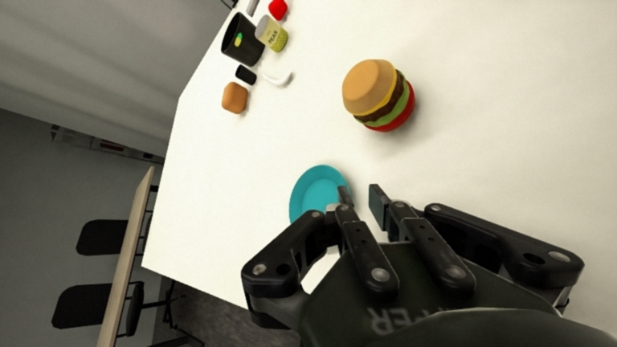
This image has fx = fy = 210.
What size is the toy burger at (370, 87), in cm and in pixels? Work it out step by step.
Actual size ≈ 6.9 cm
Edges: (351, 68), (405, 122)
Size in pixels = √((405 - 351)² + (122 - 68)²) = 76 px
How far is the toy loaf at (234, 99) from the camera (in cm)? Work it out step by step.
Actual size ≈ 6.4 cm
Edges: (232, 112), (238, 83)
Size in pixels = √((238 - 232)² + (112 - 83)²) = 30 px
Distance = focal length · actual size / size in pixels = 210 · 6.4 / 30 = 44.8 cm
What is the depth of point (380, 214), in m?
0.143
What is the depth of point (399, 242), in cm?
9.8
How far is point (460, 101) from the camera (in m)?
0.167
